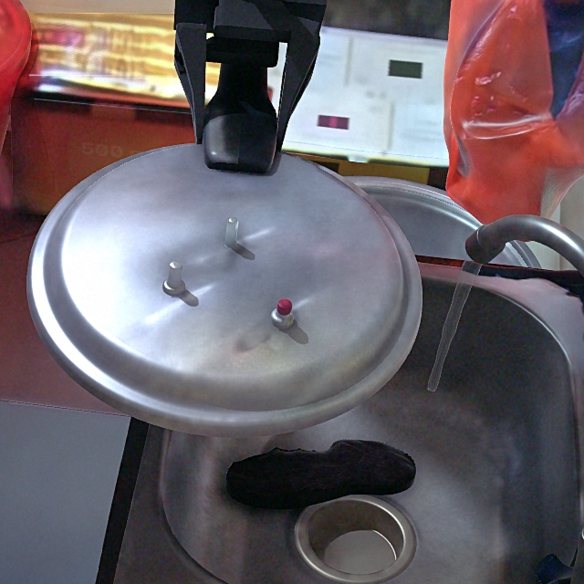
Query: Distance between the metal tap at (556, 237) and the large steel pot lid at (289, 306) please
A) 416 mm
B) 283 mm
C) 192 mm
D) 131 mm
Result: C)
Query: Estimate the true distance between the surface at (452, 273) and the surface at (218, 357).
A) 324 mm
B) 910 mm
C) 1525 mm
D) 543 mm
Result: D)
Query: What distance separates the large steel pot lid at (289, 306) from the camera?
A) 616 mm
B) 1828 mm
C) 358 mm
D) 1061 mm
Result: D)
Query: Roughly how far is the surface at (366, 236) from the surface at (138, 82) in the actual scene?
A) 357 mm
B) 720 mm
C) 1452 mm
Result: C)
Query: The surface at (140, 309) and the surface at (417, 158): distance?
A) 1445 mm
B) 2841 mm
Result: A)
Query: How far back from the lens is the surface at (218, 357)?
A) 432 mm
B) 1052 mm
C) 674 mm
Result: B)
